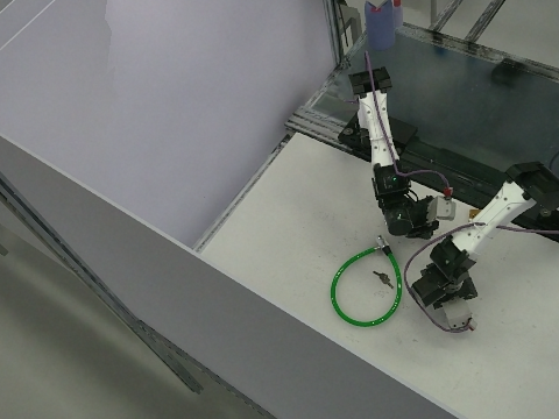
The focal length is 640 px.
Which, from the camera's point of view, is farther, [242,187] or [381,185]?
[242,187]

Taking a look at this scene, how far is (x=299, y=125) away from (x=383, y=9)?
0.45 m

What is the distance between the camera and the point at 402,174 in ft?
4.91

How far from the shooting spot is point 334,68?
2178 mm

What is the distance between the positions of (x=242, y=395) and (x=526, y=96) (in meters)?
1.21

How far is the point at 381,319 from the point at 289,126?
73.7cm

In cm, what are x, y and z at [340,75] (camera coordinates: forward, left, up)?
(215.6, -20.4, 45.0)

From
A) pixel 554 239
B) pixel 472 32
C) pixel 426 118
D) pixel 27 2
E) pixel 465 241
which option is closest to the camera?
pixel 27 2

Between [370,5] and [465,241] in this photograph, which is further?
[370,5]

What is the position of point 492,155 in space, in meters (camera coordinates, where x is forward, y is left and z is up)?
(1.870, -0.612, 0.156)

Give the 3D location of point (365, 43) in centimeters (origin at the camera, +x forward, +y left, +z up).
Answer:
(221.3, -29.3, 56.9)

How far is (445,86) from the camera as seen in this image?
6.697ft

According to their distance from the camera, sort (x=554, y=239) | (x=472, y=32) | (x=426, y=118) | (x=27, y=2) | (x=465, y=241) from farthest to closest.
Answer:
1. (x=472, y=32)
2. (x=426, y=118)
3. (x=554, y=239)
4. (x=465, y=241)
5. (x=27, y=2)

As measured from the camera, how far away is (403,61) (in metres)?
2.13

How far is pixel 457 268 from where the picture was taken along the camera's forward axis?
137.1cm

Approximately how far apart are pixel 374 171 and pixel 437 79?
692 mm

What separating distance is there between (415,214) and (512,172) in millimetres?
316

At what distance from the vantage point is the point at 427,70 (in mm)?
2092

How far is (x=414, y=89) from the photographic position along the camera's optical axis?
206.1cm

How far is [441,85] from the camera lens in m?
2.05

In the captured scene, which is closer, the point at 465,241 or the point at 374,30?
the point at 465,241

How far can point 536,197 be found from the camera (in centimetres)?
129.7

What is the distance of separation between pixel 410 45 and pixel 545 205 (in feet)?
3.26
